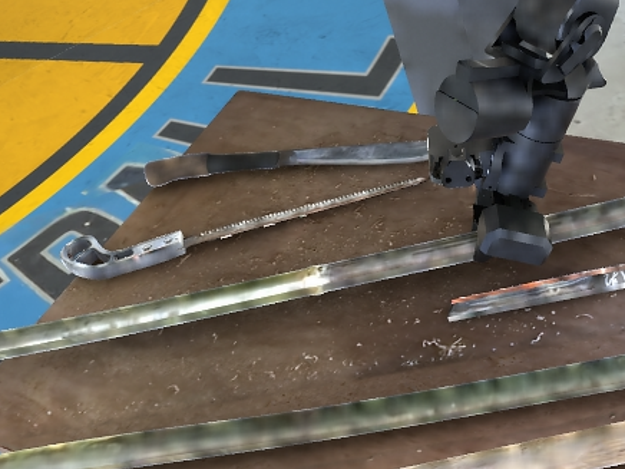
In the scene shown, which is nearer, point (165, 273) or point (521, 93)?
point (521, 93)

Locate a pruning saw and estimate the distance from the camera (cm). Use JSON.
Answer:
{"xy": [144, 253], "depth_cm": 146.8}

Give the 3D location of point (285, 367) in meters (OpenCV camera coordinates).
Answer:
(-0.025, 0.126, 1.299)

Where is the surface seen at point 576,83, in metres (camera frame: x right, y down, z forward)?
(0.226, -0.128, 1.174)

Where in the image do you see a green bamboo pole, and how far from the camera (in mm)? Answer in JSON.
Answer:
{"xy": [36, 333], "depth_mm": 1382}

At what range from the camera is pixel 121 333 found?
53.89 inches

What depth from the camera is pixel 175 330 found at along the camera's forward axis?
54.60 inches

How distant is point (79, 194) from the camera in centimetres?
302.8

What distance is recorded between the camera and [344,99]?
9.812 feet

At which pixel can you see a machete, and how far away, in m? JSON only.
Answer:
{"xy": [344, 154], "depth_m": 1.510}

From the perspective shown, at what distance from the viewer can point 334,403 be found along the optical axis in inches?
49.04

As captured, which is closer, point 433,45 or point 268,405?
point 268,405

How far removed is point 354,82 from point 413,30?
115.0cm

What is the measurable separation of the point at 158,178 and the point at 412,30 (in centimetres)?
49.2

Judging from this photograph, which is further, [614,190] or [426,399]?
[614,190]

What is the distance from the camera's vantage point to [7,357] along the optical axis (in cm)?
139.5

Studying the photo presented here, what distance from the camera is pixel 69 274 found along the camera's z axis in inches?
111.34

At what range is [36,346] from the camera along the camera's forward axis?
138.1 centimetres

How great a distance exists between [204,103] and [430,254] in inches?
74.58

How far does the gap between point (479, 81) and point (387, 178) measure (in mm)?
345
